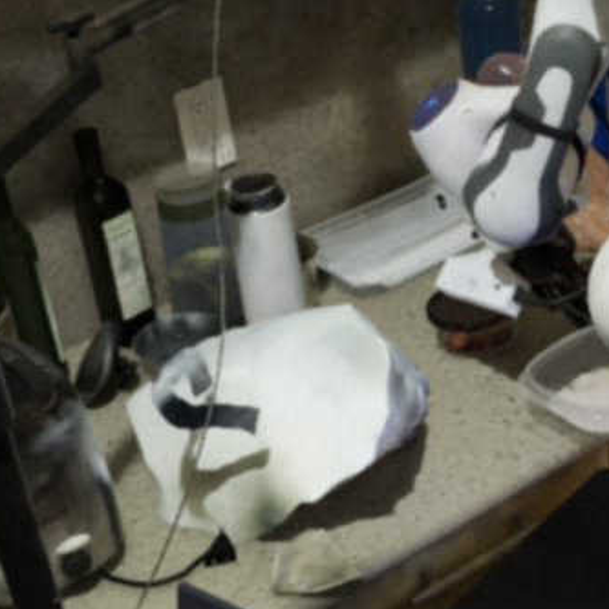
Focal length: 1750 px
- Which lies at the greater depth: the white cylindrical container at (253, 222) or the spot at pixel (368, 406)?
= white cylindrical container at (253, 222)
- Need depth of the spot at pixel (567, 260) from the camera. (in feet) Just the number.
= 6.1
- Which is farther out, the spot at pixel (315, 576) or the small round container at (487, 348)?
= small round container at (487, 348)
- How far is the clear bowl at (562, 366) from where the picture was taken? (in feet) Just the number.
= 6.3
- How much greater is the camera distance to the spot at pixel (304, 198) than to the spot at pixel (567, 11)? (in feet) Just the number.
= 2.5
